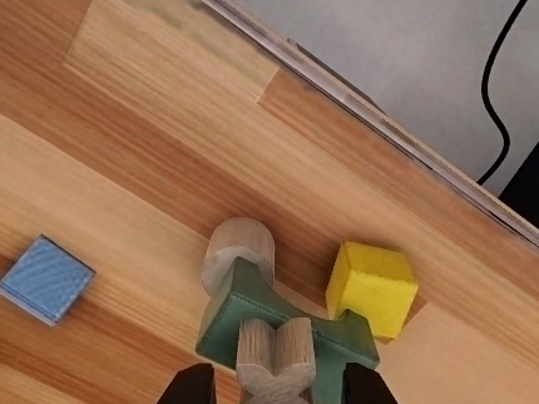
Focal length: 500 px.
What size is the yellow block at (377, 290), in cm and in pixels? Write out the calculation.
Physical size ≈ 3.8 cm
Edges: (331, 275), (412, 302)
Size in pixels = √((412 − 331)² + (302 − 275)²) = 85 px
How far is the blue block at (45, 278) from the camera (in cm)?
21.8
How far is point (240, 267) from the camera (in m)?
0.18
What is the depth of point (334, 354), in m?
0.18
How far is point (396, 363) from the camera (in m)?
0.25
